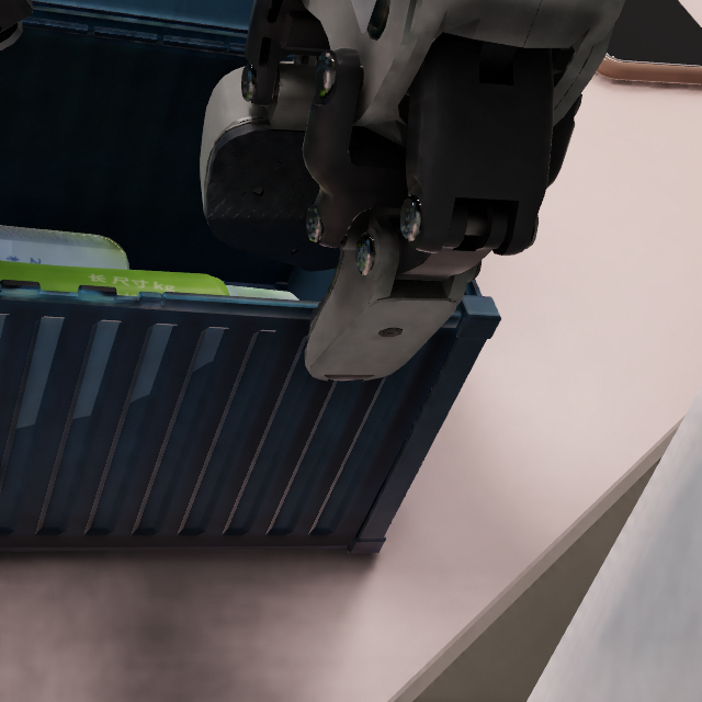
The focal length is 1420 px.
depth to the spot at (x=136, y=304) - 30.2 centimeters
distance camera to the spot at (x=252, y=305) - 31.1 centimeters
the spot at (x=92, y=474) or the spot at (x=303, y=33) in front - The spot at (x=303, y=33)
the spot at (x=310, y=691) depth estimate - 35.2 centimeters
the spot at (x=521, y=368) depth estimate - 46.8 centimeters
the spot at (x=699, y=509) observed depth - 10.1 centimeters
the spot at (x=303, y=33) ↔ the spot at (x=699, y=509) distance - 20.5 centimeters
